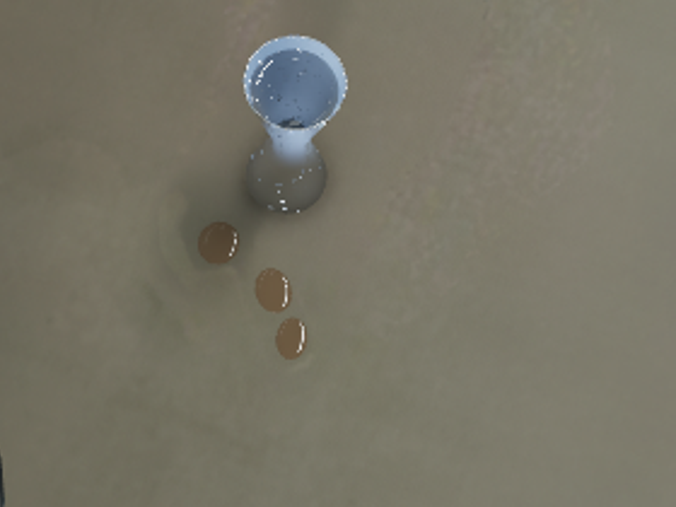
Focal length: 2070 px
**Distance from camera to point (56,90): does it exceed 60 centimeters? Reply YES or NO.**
YES

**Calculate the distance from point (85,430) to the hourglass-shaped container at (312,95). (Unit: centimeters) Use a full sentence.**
Taking depth into account, point (85,430) and the hourglass-shaped container at (312,95) are 19.5 centimeters apart.

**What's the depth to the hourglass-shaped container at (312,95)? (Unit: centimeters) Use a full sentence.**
The camera sees the hourglass-shaped container at (312,95) at a depth of 91.7 centimeters.

